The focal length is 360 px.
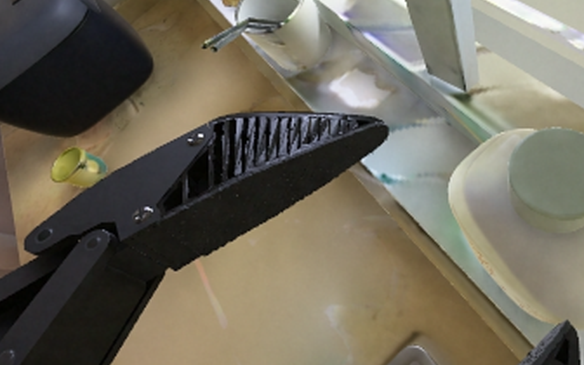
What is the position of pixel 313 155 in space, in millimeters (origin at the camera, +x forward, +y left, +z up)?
(110, -8, 9)

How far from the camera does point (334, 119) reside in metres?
0.115

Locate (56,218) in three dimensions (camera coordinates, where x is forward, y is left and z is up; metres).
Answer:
(0.117, 0.057, -0.007)

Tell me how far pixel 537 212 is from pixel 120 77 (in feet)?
2.861

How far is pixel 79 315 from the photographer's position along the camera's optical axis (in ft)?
0.355

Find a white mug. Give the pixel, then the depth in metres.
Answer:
[299,33], 0.419 metres

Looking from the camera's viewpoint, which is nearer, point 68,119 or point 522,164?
point 522,164

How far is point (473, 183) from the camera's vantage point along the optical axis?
15.7 cm

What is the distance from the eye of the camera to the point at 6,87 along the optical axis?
2.519 ft

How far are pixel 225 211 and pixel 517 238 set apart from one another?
0.382 ft

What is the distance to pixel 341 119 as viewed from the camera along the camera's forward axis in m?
0.114

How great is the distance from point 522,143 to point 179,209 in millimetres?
116

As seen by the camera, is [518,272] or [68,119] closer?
[518,272]

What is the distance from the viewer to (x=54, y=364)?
0.107 m

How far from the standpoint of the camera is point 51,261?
116mm

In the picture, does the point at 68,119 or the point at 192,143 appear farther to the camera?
the point at 68,119

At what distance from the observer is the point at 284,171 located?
11.1 cm

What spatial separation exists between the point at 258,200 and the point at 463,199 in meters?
0.110
